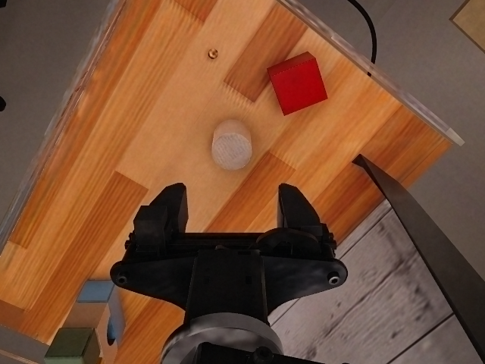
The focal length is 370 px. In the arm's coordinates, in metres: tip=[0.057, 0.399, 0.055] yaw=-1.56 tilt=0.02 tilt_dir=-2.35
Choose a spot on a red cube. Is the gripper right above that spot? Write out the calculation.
Red cube: pixel (286, 80)
Where the gripper would land: (233, 162)
Gap right in the image ≈ 0.036 m
Gap up in the image ≈ 0.058 m
Image right, in the arm's axes = (cos(yaw), sin(yaw)) = (cos(-1.56), sin(-1.56)) = (0.011, -1.000)
Image up, in the arm's axes = (-sin(yaw), cos(yaw)) = (1.000, 0.011)
Move = gap right × image right + gap up × image up = 0.036 × (0.011, -1.000) + 0.058 × (1.000, 0.011) = (0.058, -0.035) m
New position = tip + move = (0.057, 0.399) + (0.058, -0.035) = (0.115, 0.364) m
Distance to move = √(0.058² + (-0.035)²) = 0.068 m
Lined up (within 0.02 m)? 0.068 ≥ 0.02, so no
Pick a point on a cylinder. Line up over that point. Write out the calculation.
Cylinder: pixel (229, 150)
Where the gripper would land: (233, 162)
Gap right in the image ≈ -0.002 m
Gap up in the image ≈ 0.009 m
Image right, in the arm's axes = (cos(yaw), sin(yaw)) = (cos(-1.56), sin(-1.56)) = (0.011, -1.000)
Image up, in the arm's axes = (-sin(yaw), cos(yaw)) = (1.000, 0.011)
Move = gap right × image right + gap up × image up = -0.002 × (0.011, -1.000) + 0.009 × (1.000, 0.011) = (0.009, 0.002) m
New position = tip + move = (0.057, 0.399) + (0.009, 0.002) = (0.066, 0.401) m
Distance to move = √(0.009² + 0.002²) = 0.009 m
Lined up to begin with (within 0.02 m)? 0.009 < 0.02, so yes
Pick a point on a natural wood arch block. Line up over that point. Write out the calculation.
Natural wood arch block: pixel (108, 352)
Where the gripper would land: (233, 162)
Gap right in the image ≈ -0.112 m
Gap up in the image ≈ -0.176 m
Image right, in the arm's axes = (cos(yaw), sin(yaw)) = (cos(-1.56), sin(-1.56)) = (0.011, -1.000)
Image up, in the arm's axes = (-sin(yaw), cos(yaw)) = (1.000, 0.011)
Move = gap right × image right + gap up × image up = -0.112 × (0.011, -1.000) + (-0.176) × (1.000, 0.011) = (-0.177, 0.110) m
New position = tip + move = (0.057, 0.399) + (-0.177, 0.110) = (-0.120, 0.509) m
Distance to move = √((-0.177)² + 0.110²) = 0.208 m
Lined up to begin with (within 0.02 m)? 0.208 ≥ 0.02, so no
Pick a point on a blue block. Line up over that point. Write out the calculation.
Blue block: pixel (95, 287)
Where the gripper would land: (233, 162)
Gap right in the image ≈ -0.128 m
Gap up in the image ≈ -0.134 m
Image right, in the arm's axes = (cos(yaw), sin(yaw)) = (cos(-1.56), sin(-1.56)) = (0.011, -1.000)
Image up, in the arm's axes = (-sin(yaw), cos(yaw)) = (1.000, 0.011)
Move = gap right × image right + gap up × image up = -0.128 × (0.011, -1.000) + (-0.134) × (1.000, 0.011) = (-0.135, 0.127) m
New position = tip + move = (0.057, 0.399) + (-0.135, 0.127) = (-0.078, 0.526) m
Distance to move = √((-0.135)² + 0.127²) = 0.185 m
Lined up to begin with (within 0.02 m)? 0.185 ≥ 0.02, so no
